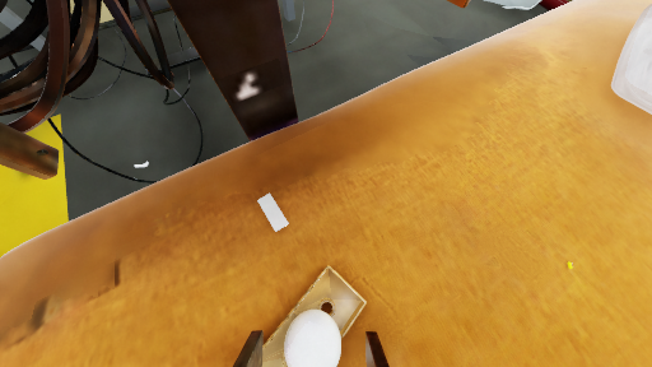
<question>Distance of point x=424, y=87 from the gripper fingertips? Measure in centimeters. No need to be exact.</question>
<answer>31 centimeters.</answer>
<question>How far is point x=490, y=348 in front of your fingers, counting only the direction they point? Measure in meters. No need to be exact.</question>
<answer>0.02 meters.</answer>
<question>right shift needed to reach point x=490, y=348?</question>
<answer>Yes.</answer>
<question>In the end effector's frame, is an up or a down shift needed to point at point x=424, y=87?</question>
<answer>Up.</answer>
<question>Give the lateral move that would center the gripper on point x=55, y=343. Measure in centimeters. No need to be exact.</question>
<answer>Left by 19 centimeters.</answer>
